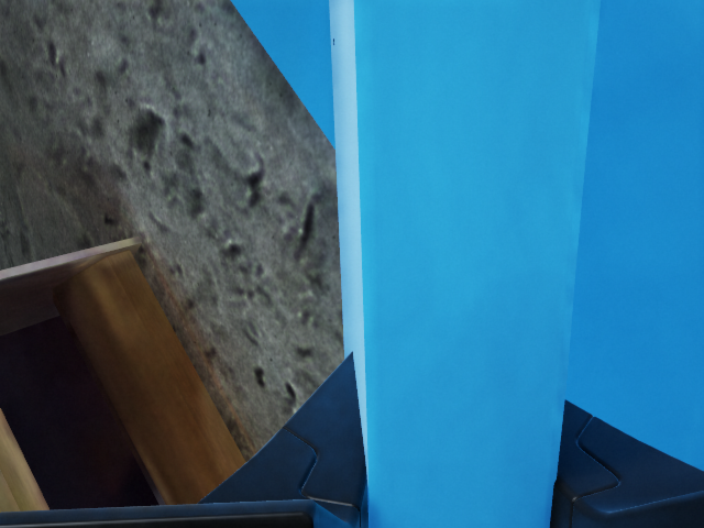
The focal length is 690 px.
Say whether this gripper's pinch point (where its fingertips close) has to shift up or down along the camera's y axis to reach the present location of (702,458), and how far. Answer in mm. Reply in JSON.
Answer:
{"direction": "down", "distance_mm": 40}

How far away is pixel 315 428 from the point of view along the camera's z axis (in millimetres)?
76

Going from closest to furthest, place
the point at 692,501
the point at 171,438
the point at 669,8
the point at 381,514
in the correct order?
the point at 692,501, the point at 381,514, the point at 669,8, the point at 171,438

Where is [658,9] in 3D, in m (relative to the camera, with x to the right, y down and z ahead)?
(0.079, -0.066, 0.178)

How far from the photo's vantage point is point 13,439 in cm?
36.1

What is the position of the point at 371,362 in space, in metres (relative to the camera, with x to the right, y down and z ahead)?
(0.002, 0.008, 0.057)

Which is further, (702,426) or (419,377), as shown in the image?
(702,426)

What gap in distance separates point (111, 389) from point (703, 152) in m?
0.346

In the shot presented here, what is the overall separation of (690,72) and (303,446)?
0.156 metres

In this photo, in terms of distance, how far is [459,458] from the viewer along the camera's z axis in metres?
0.060

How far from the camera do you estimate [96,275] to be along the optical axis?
1.378 feet

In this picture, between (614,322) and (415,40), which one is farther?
(614,322)

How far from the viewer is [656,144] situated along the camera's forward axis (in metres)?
0.188

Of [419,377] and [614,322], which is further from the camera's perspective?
[614,322]

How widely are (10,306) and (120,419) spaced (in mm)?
100

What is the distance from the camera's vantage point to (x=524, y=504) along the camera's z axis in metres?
0.063

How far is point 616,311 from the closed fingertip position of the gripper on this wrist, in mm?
122

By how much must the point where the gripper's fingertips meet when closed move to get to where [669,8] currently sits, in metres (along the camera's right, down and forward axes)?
(0.073, -0.083, 0.065)

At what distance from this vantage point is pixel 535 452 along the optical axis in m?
0.061

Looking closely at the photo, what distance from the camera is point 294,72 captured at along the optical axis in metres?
0.275

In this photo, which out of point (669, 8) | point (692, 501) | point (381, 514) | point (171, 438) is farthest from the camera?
point (171, 438)

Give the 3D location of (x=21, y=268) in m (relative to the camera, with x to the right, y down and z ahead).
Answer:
(-0.190, 0.003, 0.396)

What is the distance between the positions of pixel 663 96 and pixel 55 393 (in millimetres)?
406

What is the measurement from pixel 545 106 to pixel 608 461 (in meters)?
0.036

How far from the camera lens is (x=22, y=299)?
428 mm

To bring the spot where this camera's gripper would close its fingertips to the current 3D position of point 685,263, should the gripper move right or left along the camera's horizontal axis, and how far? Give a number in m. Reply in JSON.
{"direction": "right", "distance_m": 0.085}
